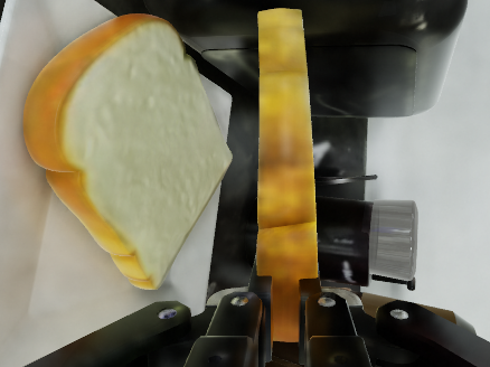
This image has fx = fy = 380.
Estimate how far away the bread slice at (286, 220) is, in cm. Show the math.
Real size ≈ 13.5 cm
Opposite edges: (286, 8), (286, 342)
Size in the image = 342 - 8 = 334 px
Distance = focal length · real size / size in the image = 380 · 13.5 / 334 = 15.4 cm
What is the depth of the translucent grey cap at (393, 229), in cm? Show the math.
Real size ≈ 8.0 cm
Opposite edges: (391, 282), (395, 200)
Size in the image = √((395 - 391)² + (282 - 200)²) = 82 px
Distance = focal length · real size / size in the image = 380 · 8.0 / 82 = 37.1 cm
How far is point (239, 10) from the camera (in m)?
0.201
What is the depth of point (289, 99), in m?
0.149
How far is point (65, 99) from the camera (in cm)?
14.8
